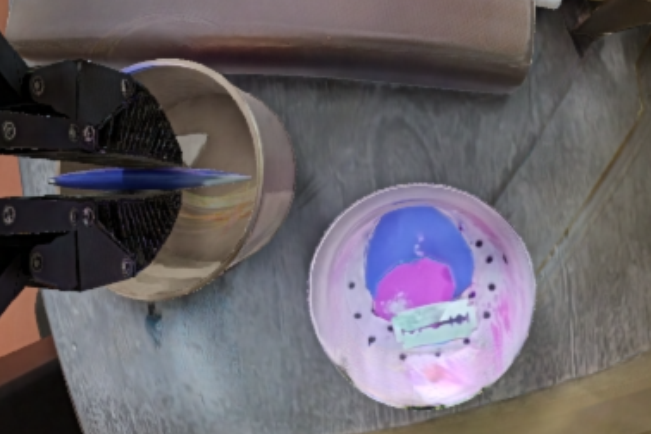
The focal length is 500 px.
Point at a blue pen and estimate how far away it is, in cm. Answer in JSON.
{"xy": [116, 179], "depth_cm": 18.1}
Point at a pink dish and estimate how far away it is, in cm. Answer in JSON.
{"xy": [350, 326], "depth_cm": 25.4}
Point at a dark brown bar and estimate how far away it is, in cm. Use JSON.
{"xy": [326, 16], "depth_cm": 21.5}
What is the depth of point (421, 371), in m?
0.25
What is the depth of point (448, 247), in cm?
25.3
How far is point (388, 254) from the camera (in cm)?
25.5
